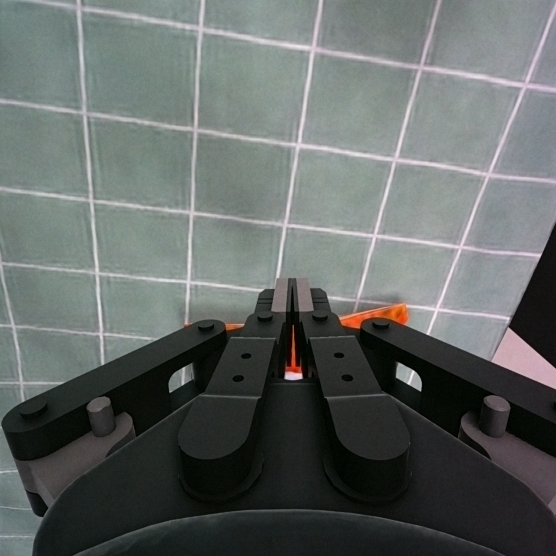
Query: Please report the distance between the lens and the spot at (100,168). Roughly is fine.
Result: 17 centimeters
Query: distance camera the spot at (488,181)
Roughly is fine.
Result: 18 centimeters
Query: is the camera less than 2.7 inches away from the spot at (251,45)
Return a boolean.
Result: false
